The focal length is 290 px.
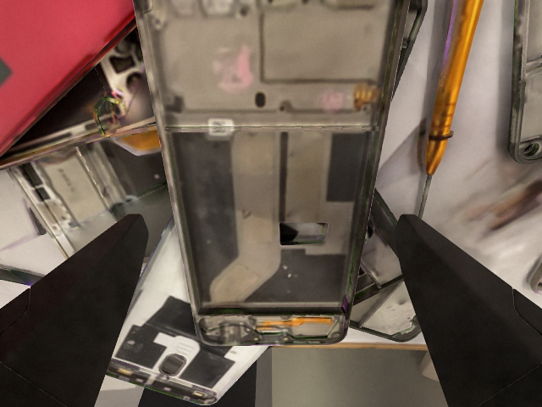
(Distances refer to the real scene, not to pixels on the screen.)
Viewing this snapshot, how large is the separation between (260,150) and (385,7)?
0.056 meters

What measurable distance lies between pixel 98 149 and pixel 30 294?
79 mm

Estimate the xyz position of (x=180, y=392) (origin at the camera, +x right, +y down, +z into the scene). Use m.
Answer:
(-0.058, 0.120, 0.186)

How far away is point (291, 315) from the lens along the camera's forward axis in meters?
0.140

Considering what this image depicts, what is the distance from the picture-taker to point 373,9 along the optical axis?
83mm

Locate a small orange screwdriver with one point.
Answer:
(445, 102)

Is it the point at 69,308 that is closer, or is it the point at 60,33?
the point at 69,308

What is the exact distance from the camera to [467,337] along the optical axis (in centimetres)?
6.8

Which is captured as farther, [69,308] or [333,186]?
[333,186]

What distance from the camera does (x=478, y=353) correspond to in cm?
6.5

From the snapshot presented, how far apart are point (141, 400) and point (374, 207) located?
0.377 meters

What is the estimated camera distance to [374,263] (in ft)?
0.466

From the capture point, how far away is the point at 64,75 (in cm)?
10.5

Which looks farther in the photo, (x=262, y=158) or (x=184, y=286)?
(x=184, y=286)

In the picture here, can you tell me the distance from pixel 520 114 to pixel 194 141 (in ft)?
0.437

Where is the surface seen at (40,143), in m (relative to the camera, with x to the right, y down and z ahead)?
(-0.095, -0.025, 0.120)

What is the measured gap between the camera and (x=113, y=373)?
0.579 ft

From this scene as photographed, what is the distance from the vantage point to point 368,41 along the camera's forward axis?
0.087 meters
